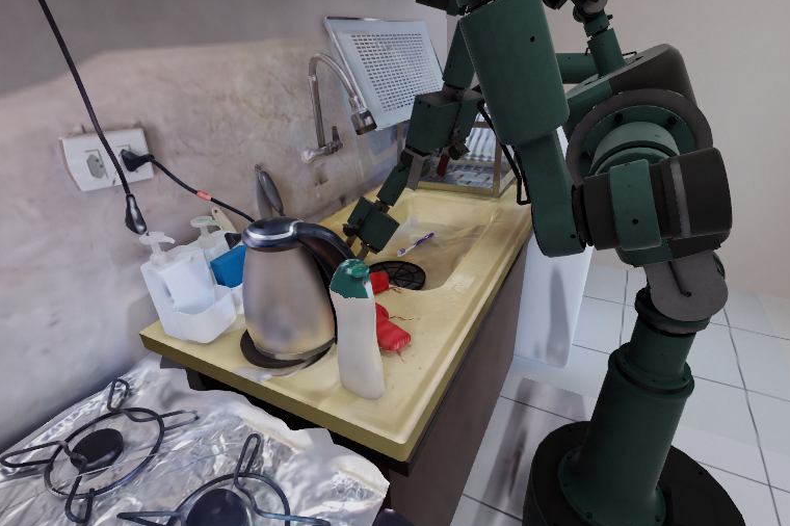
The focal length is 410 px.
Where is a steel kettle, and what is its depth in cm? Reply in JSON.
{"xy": [295, 325], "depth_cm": 60.9}
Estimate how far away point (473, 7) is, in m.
0.329
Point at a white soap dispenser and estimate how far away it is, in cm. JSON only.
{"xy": [188, 310], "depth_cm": 69.7}
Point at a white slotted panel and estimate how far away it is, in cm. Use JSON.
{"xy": [359, 77], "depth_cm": 108.6}
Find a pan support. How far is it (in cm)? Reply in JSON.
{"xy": [153, 451], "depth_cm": 56.4}
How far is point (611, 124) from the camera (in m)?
0.526
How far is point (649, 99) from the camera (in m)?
0.505
